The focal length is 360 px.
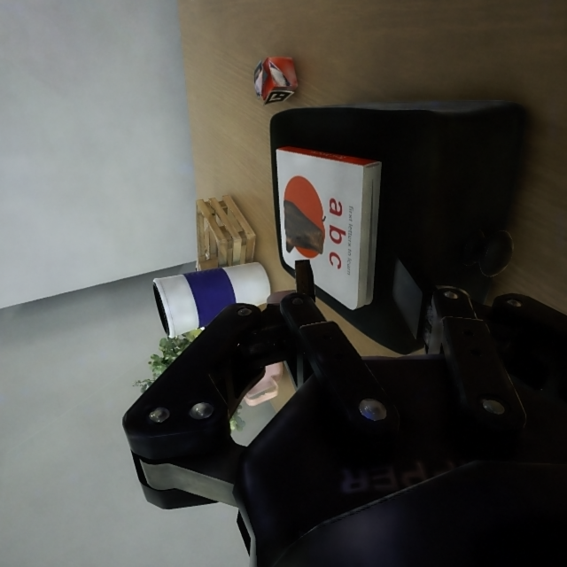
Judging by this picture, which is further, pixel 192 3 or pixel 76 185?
pixel 76 185

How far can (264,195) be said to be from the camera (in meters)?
0.495

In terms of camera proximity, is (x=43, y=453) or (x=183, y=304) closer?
(x=183, y=304)

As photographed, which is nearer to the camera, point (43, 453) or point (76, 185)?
point (43, 453)

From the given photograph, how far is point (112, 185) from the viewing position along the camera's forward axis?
0.805 metres

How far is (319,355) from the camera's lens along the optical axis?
0.303 feet

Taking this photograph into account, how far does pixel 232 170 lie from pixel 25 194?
46.5 centimetres

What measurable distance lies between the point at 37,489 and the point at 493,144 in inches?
30.74

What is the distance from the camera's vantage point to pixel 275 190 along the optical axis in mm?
313

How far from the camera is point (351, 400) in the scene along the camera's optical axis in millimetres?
78

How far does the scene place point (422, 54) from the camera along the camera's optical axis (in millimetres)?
230

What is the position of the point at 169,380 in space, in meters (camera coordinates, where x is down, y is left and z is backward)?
(0.025, 0.029, -0.093)

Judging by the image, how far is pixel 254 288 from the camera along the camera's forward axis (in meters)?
0.542

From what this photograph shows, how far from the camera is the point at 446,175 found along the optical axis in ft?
0.552

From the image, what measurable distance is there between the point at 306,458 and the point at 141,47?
0.825 metres

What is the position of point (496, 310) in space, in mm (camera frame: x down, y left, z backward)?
(9, -71, -121)

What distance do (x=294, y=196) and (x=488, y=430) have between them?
8.29 inches
